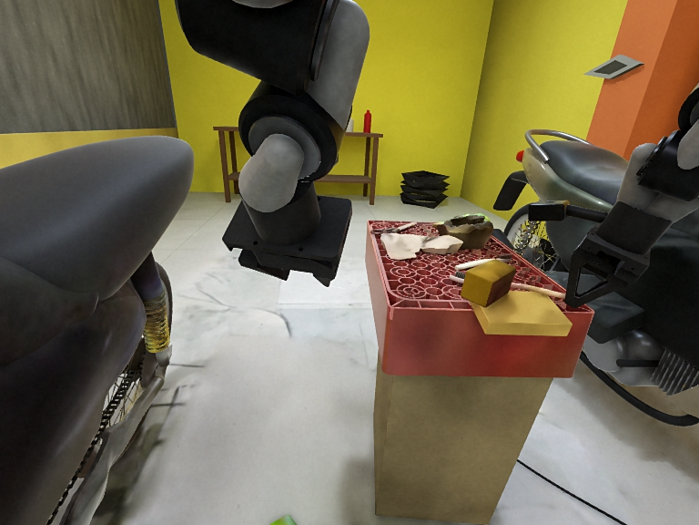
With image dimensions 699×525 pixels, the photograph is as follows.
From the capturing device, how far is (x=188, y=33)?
0.455 feet

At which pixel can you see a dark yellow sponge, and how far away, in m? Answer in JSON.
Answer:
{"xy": [484, 284], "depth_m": 0.424}

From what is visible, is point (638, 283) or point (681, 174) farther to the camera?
point (638, 283)

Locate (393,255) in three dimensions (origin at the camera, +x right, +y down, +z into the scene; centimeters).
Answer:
(8.5, -1.3, 63.0)

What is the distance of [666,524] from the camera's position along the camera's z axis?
31.27 inches

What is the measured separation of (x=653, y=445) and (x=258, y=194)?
1.41m

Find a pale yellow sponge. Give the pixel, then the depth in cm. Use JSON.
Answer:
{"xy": [527, 319], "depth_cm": 41.8}

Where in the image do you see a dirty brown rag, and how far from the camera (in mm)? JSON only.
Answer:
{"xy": [479, 230], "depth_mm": 674}

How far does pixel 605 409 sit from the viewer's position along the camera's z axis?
3.680ft

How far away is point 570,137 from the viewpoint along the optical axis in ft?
5.08

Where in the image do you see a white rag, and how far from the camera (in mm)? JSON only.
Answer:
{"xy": [438, 243], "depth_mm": 672}

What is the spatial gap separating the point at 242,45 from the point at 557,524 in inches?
43.77

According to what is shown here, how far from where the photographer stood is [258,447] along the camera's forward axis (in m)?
0.94

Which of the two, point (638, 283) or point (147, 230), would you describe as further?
point (638, 283)

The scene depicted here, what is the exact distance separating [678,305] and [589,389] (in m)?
0.49

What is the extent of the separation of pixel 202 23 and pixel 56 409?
1.533ft

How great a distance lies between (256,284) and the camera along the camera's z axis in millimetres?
1870

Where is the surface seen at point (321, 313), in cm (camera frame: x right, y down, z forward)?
(-13.7, 25.5, 161.2)

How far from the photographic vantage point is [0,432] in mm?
329

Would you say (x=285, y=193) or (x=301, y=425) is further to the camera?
(x=301, y=425)

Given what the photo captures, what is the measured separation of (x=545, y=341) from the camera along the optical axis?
0.48 m
